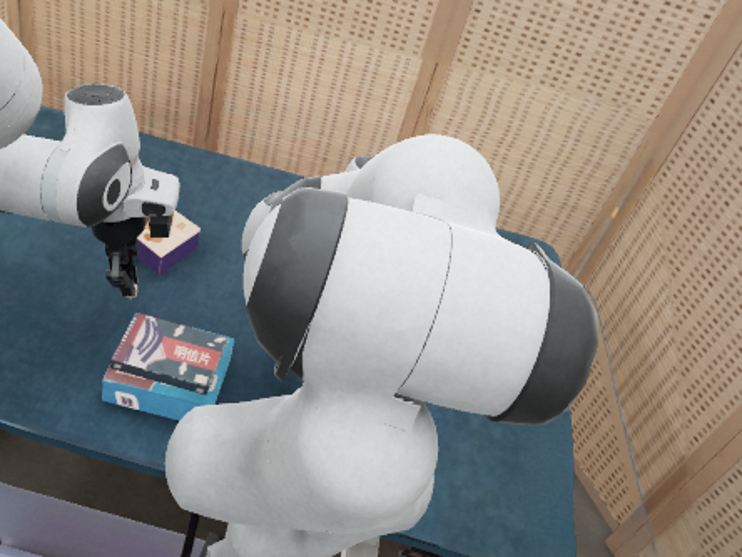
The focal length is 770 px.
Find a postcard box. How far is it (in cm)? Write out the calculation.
Position in the image: (164, 363)
Edge pixels: (122, 339), (217, 366)
Apparent span = √((217 − 122)² + (366 − 339)²) = 99 px
Real span ≈ 14.5 cm
Depth = focal length × real span ÷ apparent span = 770 × 14.5 ÷ 99 = 112.8 cm
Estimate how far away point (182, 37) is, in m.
1.849
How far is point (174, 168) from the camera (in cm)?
155.4
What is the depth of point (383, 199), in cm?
52.3
